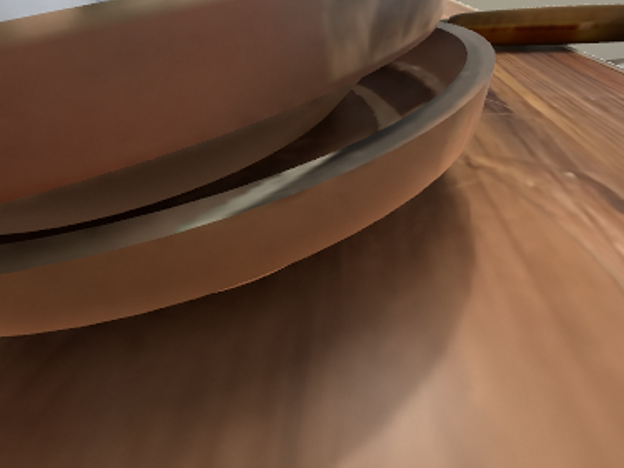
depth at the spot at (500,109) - 19.3 centimeters
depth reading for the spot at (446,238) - 11.5 centimeters
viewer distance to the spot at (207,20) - 3.9 centimeters
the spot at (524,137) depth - 16.3 centimeters
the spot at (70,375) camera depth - 9.1 centimeters
